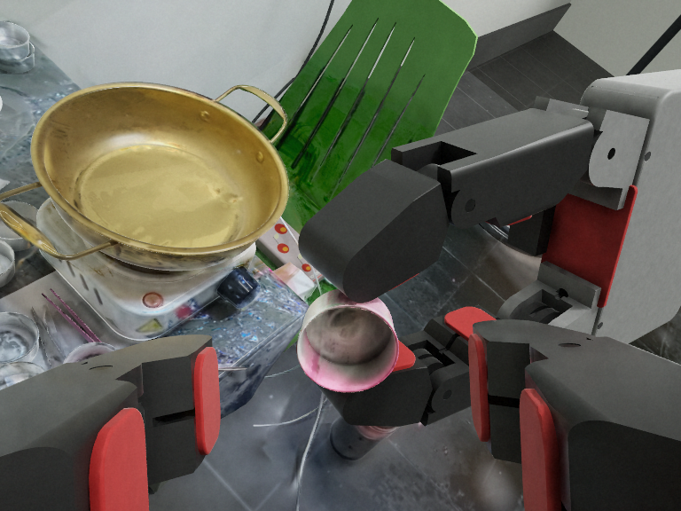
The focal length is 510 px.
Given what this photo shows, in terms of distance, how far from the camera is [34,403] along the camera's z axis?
11.1cm

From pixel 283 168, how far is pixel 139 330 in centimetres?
18.2

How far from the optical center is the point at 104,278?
1.302ft

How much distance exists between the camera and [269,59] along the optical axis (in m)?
1.084

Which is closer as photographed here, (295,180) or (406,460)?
(295,180)

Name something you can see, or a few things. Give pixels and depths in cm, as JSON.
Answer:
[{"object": "pink-stained cup", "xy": [349, 351], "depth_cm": 22.7}, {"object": "gold pot", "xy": [186, 205], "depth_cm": 45.3}]

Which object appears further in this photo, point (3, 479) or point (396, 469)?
point (396, 469)

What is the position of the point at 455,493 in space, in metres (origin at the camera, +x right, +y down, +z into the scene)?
(0.234, 0.483, 1.019)

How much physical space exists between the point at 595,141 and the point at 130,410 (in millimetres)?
228

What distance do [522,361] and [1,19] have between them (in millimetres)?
719

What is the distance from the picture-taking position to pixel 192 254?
1.191ft

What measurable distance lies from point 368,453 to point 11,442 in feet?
3.251

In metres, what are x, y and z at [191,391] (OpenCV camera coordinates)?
(-0.048, 0.044, 0.164)

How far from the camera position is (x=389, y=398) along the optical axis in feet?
0.776

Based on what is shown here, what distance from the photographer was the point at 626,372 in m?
0.108

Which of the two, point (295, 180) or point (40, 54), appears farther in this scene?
point (295, 180)

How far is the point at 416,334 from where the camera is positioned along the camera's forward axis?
0.287 metres

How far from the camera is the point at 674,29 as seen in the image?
1.258 metres
